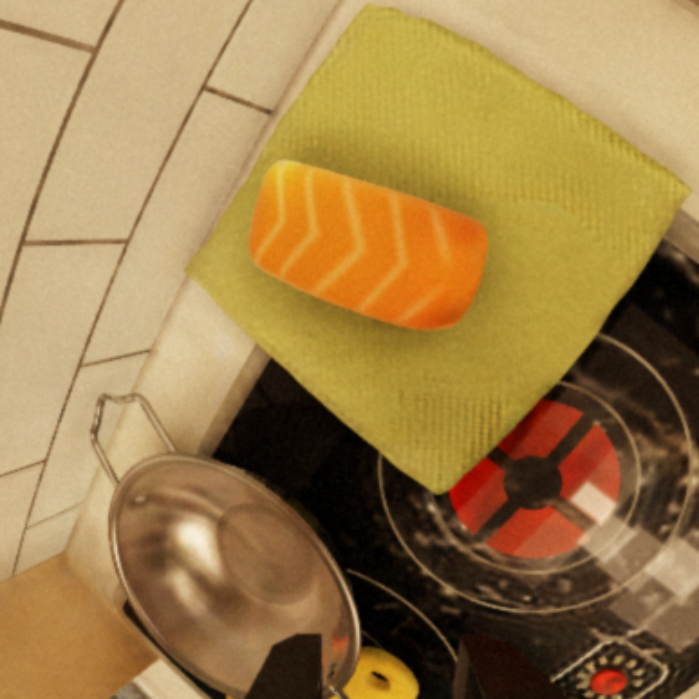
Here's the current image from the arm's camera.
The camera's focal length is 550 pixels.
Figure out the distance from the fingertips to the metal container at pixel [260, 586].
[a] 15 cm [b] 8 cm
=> [b] 8 cm
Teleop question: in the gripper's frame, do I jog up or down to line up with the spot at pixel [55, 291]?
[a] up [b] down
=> [a] up
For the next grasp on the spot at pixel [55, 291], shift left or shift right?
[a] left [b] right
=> [a] left
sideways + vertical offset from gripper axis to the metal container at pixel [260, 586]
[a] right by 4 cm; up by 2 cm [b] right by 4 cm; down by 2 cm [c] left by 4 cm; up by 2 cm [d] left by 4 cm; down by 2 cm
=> [d] left by 4 cm; down by 2 cm
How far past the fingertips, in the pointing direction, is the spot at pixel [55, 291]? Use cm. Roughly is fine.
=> 3 cm
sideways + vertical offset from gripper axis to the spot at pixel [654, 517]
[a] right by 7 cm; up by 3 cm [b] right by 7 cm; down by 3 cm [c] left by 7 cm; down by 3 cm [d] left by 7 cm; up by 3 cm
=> [a] right by 7 cm; up by 3 cm
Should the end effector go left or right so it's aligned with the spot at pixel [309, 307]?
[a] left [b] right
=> [a] left
